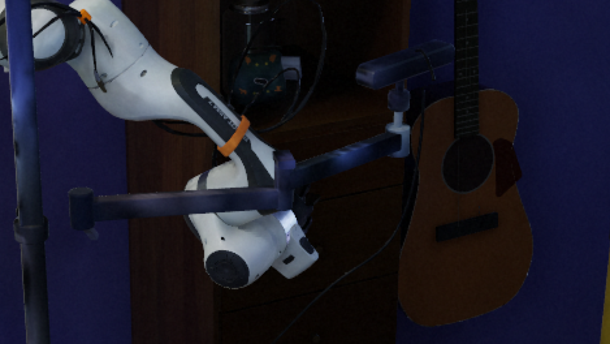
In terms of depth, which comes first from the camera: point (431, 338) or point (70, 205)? point (70, 205)
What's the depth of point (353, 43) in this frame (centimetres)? 287
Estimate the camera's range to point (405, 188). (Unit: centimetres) 323
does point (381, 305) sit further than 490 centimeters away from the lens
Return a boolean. false
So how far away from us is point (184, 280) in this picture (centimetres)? 283
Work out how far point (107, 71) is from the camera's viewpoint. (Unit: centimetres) 226
